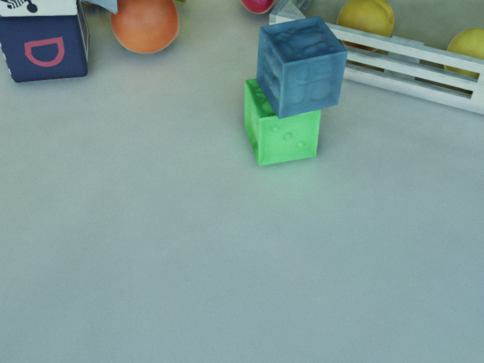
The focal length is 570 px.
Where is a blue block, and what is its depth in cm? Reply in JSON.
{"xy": [283, 70], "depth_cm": 43.0}
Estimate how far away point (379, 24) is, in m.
0.576
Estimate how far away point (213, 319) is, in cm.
40.5
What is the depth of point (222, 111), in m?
0.559
